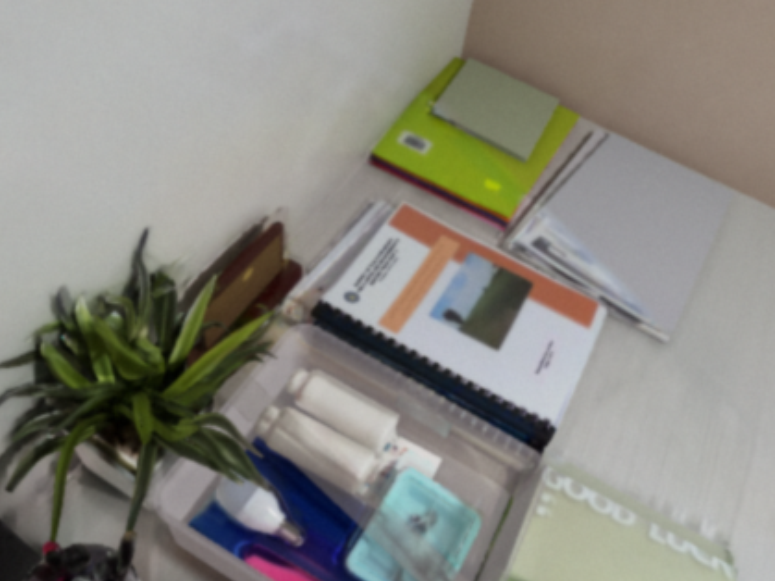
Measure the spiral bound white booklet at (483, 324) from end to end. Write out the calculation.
Physical size ≈ 30.4 cm
Opposite edges: (357, 255), (578, 377)
Size in the image = sqrt((578 - 357)^2 + (377 - 255)^2) = 252 px
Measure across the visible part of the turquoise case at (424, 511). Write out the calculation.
Physical size ≈ 9.6 cm
Opposite edges: (388, 489), (473, 542)
Size in the image = sqrt((473 - 388)^2 + (542 - 489)^2) = 100 px
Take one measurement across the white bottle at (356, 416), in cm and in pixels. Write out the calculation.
Physical size ≈ 13.3 cm
Opposite edges: (288, 378), (398, 440)
Size in the image = sqrt((398 - 288)^2 + (440 - 378)^2) = 126 px
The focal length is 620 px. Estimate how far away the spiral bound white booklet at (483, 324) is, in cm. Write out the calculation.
Depth = focal length * physical size / size in the image = 620 * 30.4 / 252 = 74.8 cm
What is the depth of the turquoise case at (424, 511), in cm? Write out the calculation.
Depth = focal length * physical size / size in the image = 620 * 9.6 / 100 = 59.5 cm
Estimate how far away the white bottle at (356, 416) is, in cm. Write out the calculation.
Depth = focal length * physical size / size in the image = 620 * 13.3 / 126 = 65.4 cm
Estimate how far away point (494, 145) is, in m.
0.97
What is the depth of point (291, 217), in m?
0.79
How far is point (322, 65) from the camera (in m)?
0.67
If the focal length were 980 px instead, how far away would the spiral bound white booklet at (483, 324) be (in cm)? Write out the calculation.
Depth = focal length * physical size / size in the image = 980 * 30.4 / 252 = 118.2 cm
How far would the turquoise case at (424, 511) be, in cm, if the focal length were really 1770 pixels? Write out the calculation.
Depth = focal length * physical size / size in the image = 1770 * 9.6 / 100 = 169.9 cm
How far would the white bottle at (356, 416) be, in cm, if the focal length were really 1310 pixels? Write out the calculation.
Depth = focal length * physical size / size in the image = 1310 * 13.3 / 126 = 138.3 cm
